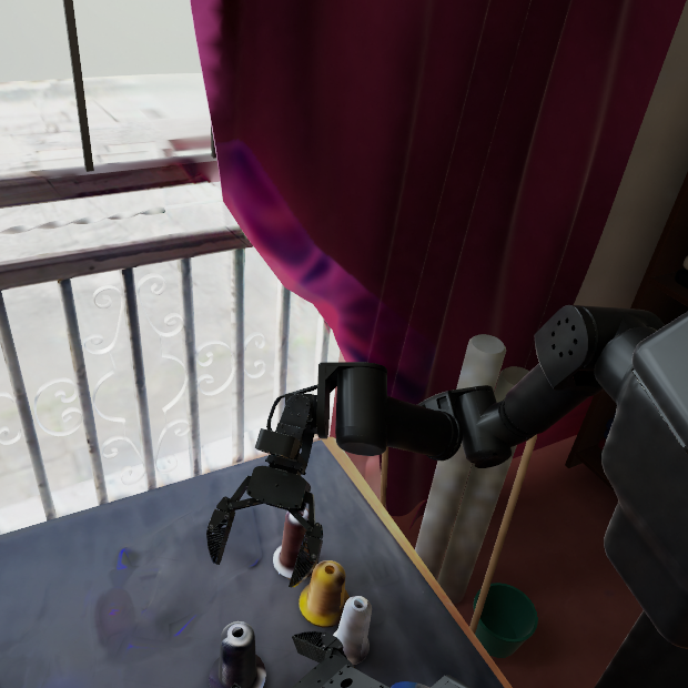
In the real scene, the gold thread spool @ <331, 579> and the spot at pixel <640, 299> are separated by 164.3 cm, point to point.
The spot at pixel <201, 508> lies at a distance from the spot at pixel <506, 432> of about 56.4 cm.
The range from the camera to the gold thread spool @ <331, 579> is 99.8 cm.
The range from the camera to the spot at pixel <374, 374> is 95.4 cm.
